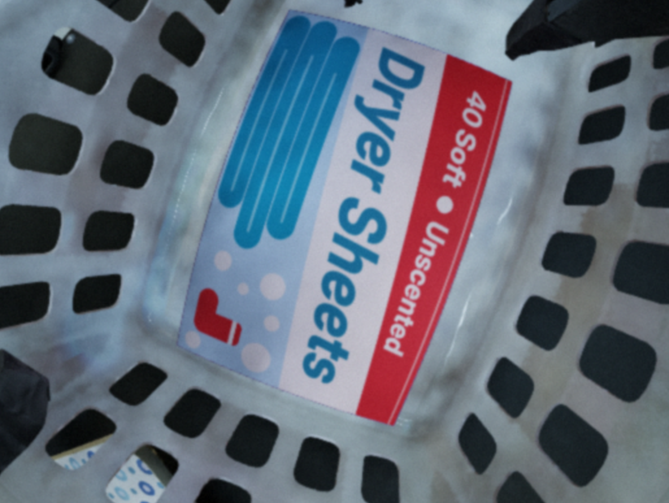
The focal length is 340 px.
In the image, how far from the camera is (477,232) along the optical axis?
129 mm

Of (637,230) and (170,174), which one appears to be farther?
(170,174)

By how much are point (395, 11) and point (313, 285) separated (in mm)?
122

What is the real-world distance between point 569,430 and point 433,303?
0.132 m

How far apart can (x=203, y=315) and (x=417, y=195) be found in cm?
7.6

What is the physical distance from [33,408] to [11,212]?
211mm

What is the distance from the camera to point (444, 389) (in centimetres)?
13.4

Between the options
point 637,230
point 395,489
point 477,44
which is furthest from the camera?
point 395,489

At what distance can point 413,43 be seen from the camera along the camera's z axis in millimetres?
94

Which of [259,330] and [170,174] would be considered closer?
[259,330]

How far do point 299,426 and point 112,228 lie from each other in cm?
12.9

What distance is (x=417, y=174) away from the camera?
9.7 centimetres

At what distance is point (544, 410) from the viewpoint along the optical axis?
0.080 metres

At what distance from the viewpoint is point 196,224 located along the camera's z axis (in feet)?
0.453

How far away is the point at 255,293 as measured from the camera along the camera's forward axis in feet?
0.337

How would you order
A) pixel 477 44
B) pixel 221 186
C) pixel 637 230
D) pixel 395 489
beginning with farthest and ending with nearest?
pixel 395 489 > pixel 477 44 > pixel 221 186 > pixel 637 230

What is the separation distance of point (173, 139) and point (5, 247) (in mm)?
165

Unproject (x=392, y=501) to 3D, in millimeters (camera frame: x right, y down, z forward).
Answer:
(29, 133, 147)

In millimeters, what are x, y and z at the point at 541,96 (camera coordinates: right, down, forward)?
(90, -69, 122)

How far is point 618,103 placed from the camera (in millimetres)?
83

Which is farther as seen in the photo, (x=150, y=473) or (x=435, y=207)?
(x=150, y=473)

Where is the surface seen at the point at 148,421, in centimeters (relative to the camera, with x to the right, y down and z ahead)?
(-6.5, 5.8, 9.7)

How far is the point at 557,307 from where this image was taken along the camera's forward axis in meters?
0.134
